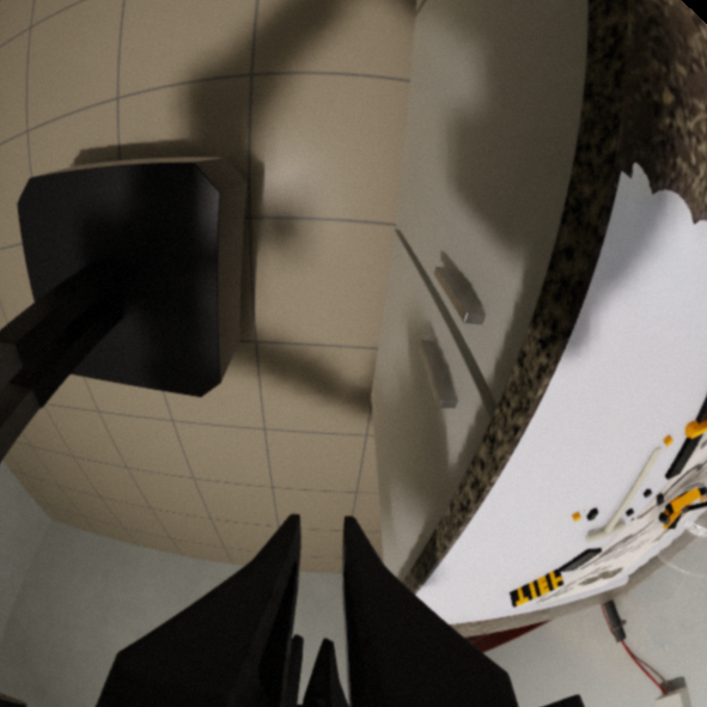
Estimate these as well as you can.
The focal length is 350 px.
Operator: Which one's nearer to the gripper jaws — the point at (x=596, y=208) or the cream hammer located at (x=601, y=532)?
Robot: the point at (x=596, y=208)
Operator: Please estimate the fingertips' distance from the point at (x=449, y=292). (Unit: centimeters)
Robot: 28.5 centimeters
Operator: Move the end effector until it points at the point at (x=517, y=278) — how far in each direction, sideways and vertical (centimeters)?
Robot: right by 13.8 centimeters and up by 7.3 centimeters
